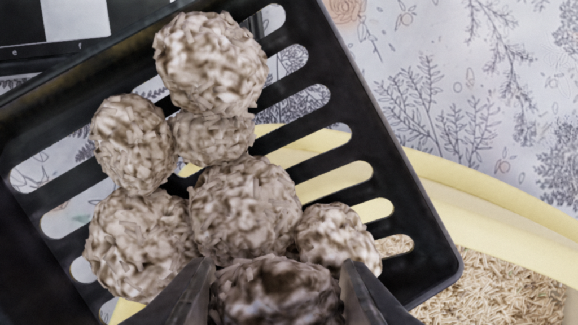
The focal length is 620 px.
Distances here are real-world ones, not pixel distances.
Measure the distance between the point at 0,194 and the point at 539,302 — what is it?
0.320 m

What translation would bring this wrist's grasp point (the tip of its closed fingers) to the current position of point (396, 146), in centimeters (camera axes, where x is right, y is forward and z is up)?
(3.0, 1.2, 2.5)

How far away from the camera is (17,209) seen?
0.177 meters

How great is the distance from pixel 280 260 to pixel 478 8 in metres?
0.327

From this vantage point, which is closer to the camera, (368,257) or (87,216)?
(368,257)

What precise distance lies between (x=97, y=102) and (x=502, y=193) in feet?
0.727

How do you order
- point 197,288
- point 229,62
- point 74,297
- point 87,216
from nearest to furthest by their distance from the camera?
1. point 197,288
2. point 229,62
3. point 74,297
4. point 87,216

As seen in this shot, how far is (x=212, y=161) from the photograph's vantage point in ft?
0.538

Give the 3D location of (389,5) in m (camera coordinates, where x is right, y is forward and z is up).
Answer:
(0.064, 0.395, 0.100)

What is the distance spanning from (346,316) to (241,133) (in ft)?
0.183

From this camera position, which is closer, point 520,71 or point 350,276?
point 350,276

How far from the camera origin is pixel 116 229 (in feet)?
0.527

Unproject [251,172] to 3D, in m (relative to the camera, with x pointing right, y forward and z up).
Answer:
(-0.010, 0.163, -0.003)

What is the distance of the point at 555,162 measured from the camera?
417 millimetres

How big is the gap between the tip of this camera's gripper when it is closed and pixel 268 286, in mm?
22

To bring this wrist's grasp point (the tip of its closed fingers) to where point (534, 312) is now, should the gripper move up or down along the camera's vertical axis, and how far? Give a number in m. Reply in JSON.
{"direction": "down", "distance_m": 0.072}

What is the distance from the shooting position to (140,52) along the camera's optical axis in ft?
0.559

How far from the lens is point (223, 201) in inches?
6.26

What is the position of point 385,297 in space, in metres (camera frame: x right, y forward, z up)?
(0.018, 0.118, -0.026)

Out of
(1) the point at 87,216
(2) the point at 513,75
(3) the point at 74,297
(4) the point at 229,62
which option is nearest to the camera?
(4) the point at 229,62

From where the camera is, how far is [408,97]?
0.400 m

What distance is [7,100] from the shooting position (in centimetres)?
14.9

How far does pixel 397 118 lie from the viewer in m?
0.400

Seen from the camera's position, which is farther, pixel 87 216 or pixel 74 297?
pixel 87 216

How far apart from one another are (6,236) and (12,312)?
22 millimetres

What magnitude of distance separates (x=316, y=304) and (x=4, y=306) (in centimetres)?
8.5

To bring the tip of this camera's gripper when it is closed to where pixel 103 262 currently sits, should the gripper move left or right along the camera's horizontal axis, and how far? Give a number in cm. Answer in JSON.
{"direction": "left", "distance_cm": 4.7}
